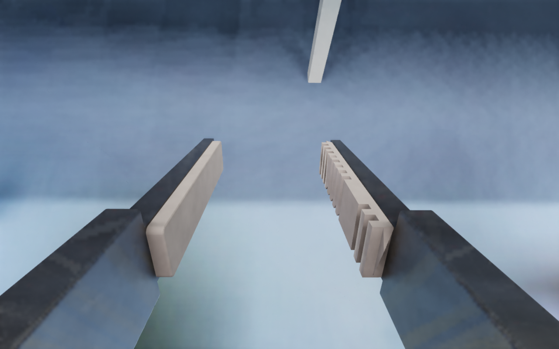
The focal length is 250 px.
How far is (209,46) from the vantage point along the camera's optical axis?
0.811m

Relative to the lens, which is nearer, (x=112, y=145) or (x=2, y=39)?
(x=112, y=145)

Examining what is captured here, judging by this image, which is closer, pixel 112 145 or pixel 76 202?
pixel 76 202

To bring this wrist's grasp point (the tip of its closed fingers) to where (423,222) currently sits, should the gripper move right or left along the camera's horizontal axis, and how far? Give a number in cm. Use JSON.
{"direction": "right", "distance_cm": 2.5}

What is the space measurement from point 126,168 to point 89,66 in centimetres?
38.1

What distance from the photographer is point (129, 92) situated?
742mm

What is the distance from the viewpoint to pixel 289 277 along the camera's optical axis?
57.3 cm

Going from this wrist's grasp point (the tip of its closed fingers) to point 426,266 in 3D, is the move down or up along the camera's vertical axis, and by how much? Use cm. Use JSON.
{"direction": "down", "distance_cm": 2.0}

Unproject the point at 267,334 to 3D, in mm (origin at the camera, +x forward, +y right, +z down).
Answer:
(533, -24, 336)

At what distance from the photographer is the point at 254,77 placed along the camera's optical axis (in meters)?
0.772

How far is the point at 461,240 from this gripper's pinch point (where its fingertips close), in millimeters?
69

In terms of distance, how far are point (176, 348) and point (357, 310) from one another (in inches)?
15.27

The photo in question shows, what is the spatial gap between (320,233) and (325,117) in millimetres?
330

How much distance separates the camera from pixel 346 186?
2.41 inches

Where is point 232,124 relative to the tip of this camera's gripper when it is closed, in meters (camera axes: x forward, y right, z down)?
(0.615, -0.130, -0.132)

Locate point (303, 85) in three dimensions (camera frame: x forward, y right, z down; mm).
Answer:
(765, 72, -269)

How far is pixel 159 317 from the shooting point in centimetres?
54.0

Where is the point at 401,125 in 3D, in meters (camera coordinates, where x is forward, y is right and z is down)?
(0.722, 0.346, -0.138)

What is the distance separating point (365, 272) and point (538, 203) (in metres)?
0.881

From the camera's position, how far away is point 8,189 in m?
0.632

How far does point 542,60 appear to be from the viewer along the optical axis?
0.821m

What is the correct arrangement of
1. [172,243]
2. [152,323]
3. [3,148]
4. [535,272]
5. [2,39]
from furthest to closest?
[2,39]
[3,148]
[535,272]
[152,323]
[172,243]

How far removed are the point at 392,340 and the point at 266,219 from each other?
371mm

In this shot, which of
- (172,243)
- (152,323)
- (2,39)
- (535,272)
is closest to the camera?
(172,243)

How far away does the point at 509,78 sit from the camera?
79.2 cm

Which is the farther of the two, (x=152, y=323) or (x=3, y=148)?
(x=3, y=148)

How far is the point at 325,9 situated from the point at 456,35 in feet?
1.923
